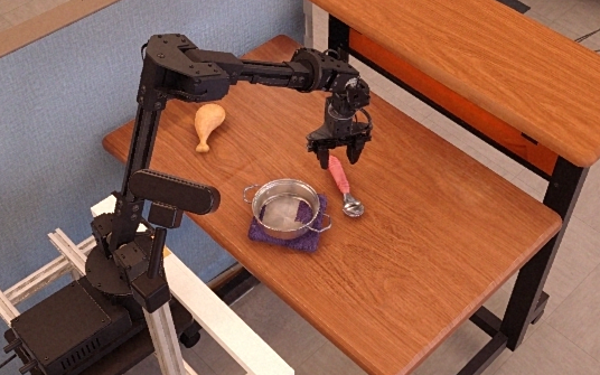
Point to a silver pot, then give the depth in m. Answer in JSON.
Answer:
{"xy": [278, 219], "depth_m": 1.186}

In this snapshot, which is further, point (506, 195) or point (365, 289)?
point (506, 195)

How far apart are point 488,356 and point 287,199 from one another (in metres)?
0.667

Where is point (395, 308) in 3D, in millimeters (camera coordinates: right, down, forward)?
(132, 167, 1104)

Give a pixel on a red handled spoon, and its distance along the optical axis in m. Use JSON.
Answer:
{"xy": [340, 178], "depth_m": 1.236}

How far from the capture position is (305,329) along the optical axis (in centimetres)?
178.6

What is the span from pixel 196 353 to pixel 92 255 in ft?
2.504

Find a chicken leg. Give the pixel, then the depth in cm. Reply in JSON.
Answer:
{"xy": [206, 122], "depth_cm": 130.5}

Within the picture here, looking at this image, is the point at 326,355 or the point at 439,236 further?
the point at 326,355

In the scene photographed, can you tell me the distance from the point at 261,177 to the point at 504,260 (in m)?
0.392

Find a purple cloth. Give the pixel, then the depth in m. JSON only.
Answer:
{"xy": [254, 233], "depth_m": 1.171}

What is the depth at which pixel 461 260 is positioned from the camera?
1.155m

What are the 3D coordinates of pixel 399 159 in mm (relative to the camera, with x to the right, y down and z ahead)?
(159, -45, 1284)

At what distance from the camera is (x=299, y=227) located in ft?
3.736

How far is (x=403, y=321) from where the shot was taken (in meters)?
1.090

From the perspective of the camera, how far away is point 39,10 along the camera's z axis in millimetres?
2545

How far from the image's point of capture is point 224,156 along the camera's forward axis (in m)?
1.294

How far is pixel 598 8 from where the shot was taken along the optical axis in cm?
252.5

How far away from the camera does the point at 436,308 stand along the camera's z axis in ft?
3.619

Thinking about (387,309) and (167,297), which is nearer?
(167,297)

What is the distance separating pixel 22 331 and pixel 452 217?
0.622m
